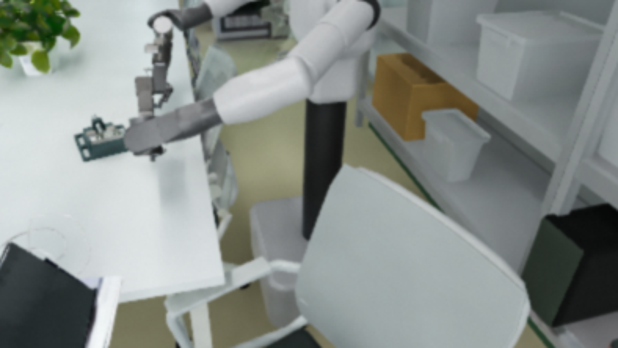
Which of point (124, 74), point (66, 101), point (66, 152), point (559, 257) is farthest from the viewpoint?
point (124, 74)

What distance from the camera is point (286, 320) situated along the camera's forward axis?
161.4 centimetres

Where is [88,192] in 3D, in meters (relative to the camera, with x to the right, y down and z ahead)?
(-0.525, 0.041, 1.102)

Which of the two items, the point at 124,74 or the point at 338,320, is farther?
the point at 124,74

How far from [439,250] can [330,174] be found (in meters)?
0.759

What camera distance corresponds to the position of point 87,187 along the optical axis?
1117 mm

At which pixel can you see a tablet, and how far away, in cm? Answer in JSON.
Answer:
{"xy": [21, 308], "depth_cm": 58.7}

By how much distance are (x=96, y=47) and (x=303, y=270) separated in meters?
1.454

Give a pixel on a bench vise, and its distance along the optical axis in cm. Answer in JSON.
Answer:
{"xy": [107, 146], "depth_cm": 121.9}

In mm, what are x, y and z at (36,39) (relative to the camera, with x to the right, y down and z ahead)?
(-942, -465, 1566)

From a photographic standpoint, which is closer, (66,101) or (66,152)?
(66,152)

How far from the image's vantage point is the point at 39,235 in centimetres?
97.3

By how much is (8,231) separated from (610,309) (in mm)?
1691

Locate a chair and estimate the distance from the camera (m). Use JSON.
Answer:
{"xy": [396, 290], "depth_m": 0.876}

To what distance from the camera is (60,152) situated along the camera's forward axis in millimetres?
1240

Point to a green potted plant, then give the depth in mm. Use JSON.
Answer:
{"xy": [8, 35], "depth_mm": 1524}

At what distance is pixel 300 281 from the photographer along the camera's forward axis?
41.76 inches

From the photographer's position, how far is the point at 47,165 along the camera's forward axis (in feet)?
3.900

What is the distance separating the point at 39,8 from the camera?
1.574m

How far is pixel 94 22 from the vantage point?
2.220m

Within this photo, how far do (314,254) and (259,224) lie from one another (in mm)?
779
